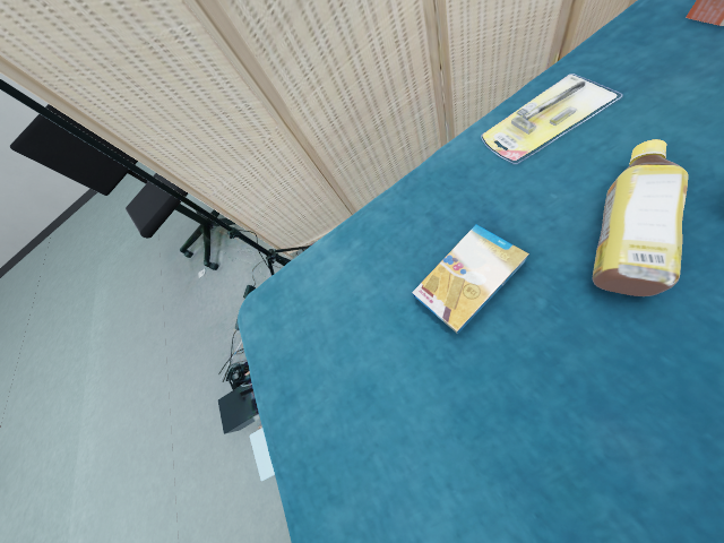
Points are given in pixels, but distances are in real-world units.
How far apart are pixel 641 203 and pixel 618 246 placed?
60 millimetres

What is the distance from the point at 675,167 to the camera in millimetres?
296

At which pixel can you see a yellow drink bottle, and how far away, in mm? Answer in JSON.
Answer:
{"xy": [638, 251], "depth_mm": 279}

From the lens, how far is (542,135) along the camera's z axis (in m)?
0.436

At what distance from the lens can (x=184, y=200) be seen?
73.5cm

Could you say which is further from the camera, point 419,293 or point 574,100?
point 574,100

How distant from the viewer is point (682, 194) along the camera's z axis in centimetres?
28.6

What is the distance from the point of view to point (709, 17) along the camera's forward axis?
0.398m

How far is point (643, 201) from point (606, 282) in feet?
0.337

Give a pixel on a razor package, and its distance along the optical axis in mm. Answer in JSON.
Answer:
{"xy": [514, 130], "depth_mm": 460}

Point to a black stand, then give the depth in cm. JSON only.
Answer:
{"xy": [275, 256], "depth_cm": 105.6}

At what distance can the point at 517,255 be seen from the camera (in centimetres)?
35.9

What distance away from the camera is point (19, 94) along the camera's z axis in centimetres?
46.4

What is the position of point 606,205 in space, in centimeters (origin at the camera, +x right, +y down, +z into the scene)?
(33.6, -9.1, 34.1)

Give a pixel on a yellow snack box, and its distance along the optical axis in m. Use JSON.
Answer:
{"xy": [466, 282], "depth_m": 0.372}

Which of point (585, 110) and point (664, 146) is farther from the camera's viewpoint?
point (585, 110)

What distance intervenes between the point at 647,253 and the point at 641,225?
36mm

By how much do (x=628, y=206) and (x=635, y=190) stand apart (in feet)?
0.076

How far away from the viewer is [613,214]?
1.027 ft

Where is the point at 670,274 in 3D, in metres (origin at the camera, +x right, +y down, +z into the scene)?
(0.326, 0.003, 0.264)

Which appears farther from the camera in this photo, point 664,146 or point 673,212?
point 664,146
